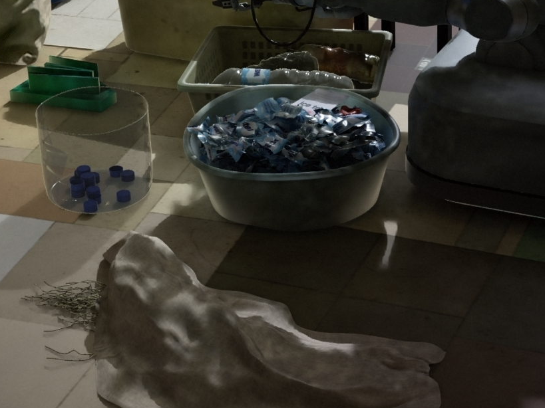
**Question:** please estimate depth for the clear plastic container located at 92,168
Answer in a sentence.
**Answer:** From the lens, the clear plastic container located at 92,168 is about 3.56 m away.

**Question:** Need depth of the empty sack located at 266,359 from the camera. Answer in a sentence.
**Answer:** Judging by eye, the empty sack located at 266,359 is 3.01 m from the camera.

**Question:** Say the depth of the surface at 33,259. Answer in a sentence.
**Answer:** The z-distance from the camera to the surface at 33,259 is 3.47 m.

